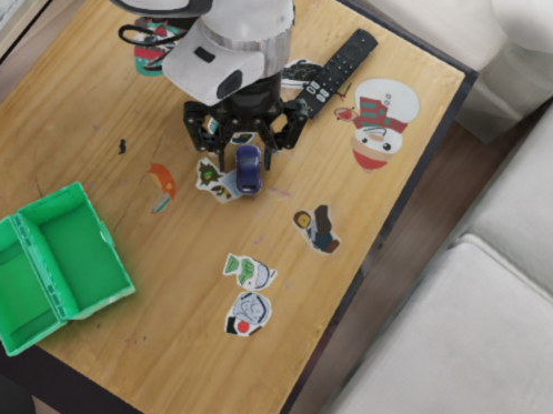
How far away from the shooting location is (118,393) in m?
0.649

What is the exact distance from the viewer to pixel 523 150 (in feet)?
4.726

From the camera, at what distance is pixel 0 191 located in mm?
698

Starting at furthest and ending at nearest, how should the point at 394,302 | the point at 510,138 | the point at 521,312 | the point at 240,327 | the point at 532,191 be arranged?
the point at 510,138 > the point at 394,302 > the point at 532,191 > the point at 521,312 > the point at 240,327

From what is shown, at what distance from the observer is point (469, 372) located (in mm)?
1211

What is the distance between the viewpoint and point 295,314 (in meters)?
0.693

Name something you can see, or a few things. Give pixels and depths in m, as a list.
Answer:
- black remote control [315,101]: 0.759 m
- green box [58,259]: 0.679 m

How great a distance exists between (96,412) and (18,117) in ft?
2.117

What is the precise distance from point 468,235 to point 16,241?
0.995 metres

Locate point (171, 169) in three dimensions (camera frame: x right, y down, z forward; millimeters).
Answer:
(-134, -48, 728)

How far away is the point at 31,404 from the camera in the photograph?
1466 mm

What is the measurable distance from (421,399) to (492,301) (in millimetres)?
272

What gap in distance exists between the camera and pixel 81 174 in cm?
71.4

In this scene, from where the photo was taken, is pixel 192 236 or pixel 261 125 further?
pixel 192 236

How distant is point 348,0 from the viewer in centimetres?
142.8

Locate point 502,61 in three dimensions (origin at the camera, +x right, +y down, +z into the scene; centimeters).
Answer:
(59.7, -38.4, 150.1)

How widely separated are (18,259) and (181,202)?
201 mm

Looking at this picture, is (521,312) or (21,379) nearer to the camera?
(21,379)
